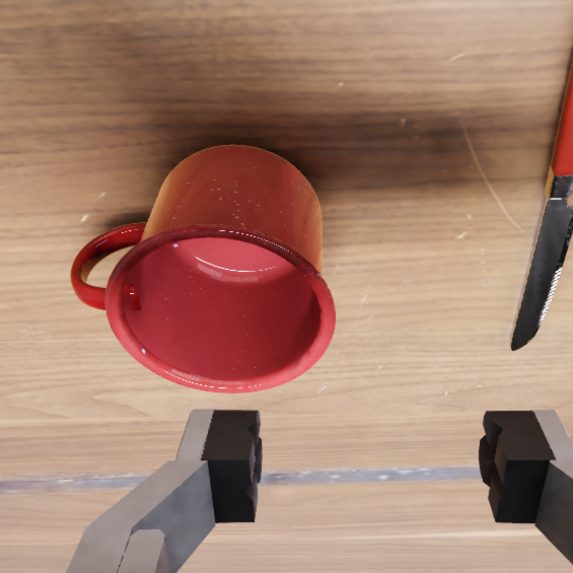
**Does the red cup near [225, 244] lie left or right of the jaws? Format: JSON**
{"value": "left"}

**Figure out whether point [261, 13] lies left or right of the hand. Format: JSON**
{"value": "left"}

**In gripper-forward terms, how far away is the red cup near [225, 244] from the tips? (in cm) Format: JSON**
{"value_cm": 18.0}

